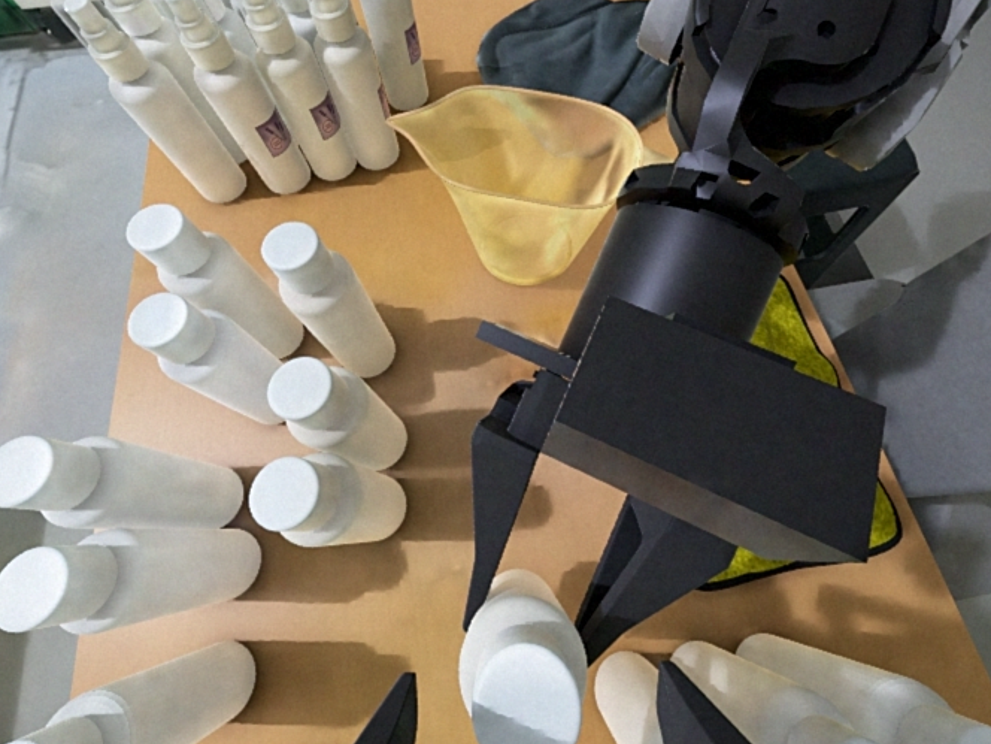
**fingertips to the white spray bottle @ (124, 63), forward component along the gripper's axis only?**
21.1 cm

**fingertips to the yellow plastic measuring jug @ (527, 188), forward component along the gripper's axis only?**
28.5 cm

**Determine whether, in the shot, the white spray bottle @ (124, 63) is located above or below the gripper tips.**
Above

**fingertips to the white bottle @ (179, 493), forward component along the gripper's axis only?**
12.3 cm

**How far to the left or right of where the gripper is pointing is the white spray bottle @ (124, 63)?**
Left: 23.0 cm

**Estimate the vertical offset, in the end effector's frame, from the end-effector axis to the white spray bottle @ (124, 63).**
Up: 19.8 cm

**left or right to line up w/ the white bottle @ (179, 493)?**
Left

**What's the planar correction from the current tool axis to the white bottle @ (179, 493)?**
Left: 17.0 cm, down: 2.5 cm

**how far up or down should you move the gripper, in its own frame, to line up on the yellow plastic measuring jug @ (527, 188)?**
Up: 13.3 cm

